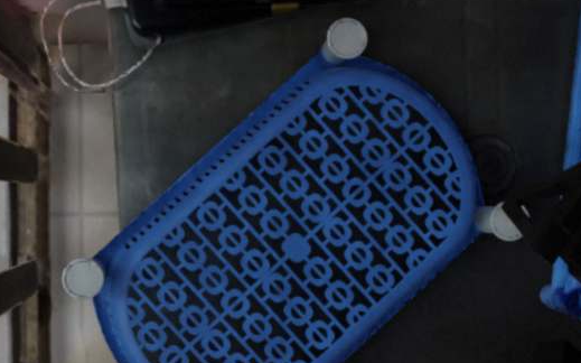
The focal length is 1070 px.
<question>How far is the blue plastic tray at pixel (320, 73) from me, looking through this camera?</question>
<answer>871 mm.</answer>
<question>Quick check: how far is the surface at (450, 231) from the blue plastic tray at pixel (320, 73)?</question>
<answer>164 mm.</answer>
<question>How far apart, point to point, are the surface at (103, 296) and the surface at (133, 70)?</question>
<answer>188 mm.</answer>
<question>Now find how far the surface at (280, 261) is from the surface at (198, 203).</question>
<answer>78 mm.</answer>
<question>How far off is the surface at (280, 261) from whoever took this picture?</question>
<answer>836 mm.</answer>
